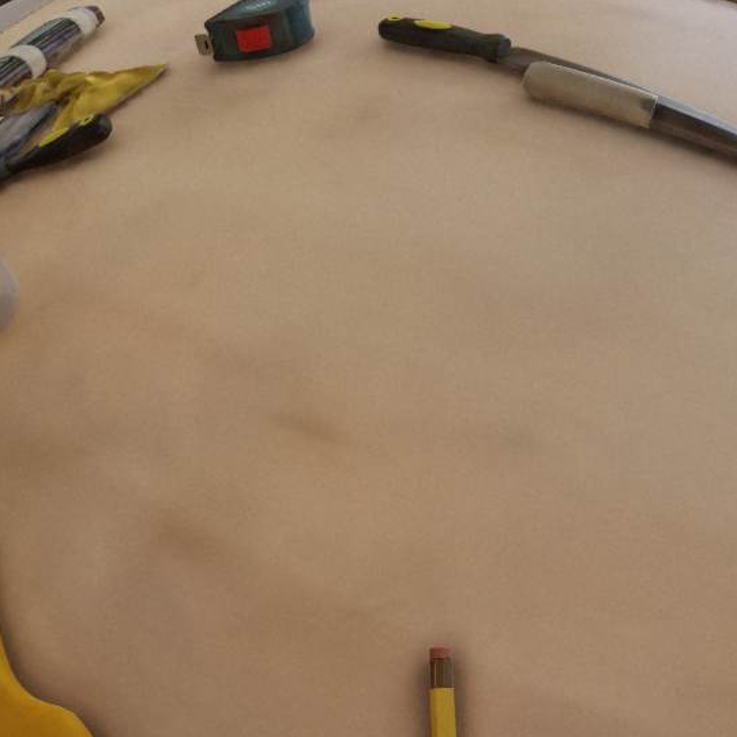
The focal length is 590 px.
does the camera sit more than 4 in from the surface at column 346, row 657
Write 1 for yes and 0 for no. 1
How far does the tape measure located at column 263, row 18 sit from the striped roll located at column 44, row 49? Straight line: 33.1 cm.
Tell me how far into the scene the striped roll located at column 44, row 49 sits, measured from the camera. The striped roll located at column 44, row 49 sits about 56.5 cm away.
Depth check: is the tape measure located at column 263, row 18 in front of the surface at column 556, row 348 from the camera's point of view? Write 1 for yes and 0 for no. 0
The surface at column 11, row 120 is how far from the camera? Close to 48.8 cm.
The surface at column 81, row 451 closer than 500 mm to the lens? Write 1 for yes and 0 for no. 1
